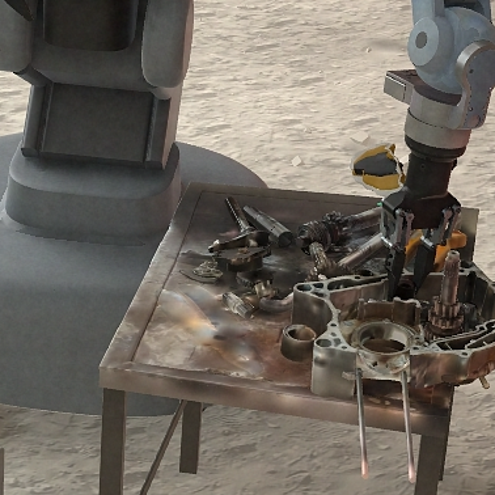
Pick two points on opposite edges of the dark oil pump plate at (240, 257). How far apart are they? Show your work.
Physical span ≈ 6.2 cm
Edges: (212, 261), (263, 258)
Span in pixels = √((263 − 212)² + (261 − 258)²) = 51 px
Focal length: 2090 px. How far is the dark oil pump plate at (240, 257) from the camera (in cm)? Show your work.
Distance = focal length × physical span / span in pixels = 2090 × 6.2 / 51 = 254.1 cm
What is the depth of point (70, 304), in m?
2.887
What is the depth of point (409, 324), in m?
2.383
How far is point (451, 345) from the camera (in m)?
2.304
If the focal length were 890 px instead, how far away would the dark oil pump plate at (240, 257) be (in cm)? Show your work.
Distance = focal length × physical span / span in pixels = 890 × 6.2 / 51 = 108.2 cm
